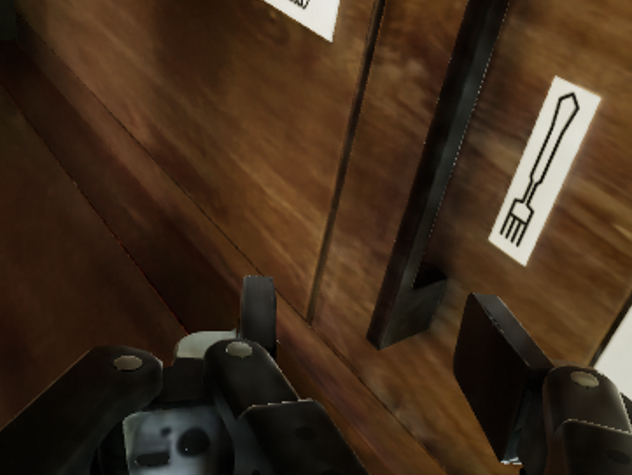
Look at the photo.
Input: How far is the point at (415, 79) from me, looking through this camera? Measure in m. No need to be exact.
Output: 0.32 metres
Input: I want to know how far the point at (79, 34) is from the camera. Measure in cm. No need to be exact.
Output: 62 centimetres
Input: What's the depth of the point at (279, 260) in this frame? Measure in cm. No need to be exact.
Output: 45 centimetres
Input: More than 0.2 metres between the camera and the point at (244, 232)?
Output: yes
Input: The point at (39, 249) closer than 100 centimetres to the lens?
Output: yes
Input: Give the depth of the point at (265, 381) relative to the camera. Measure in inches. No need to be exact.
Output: 4 inches
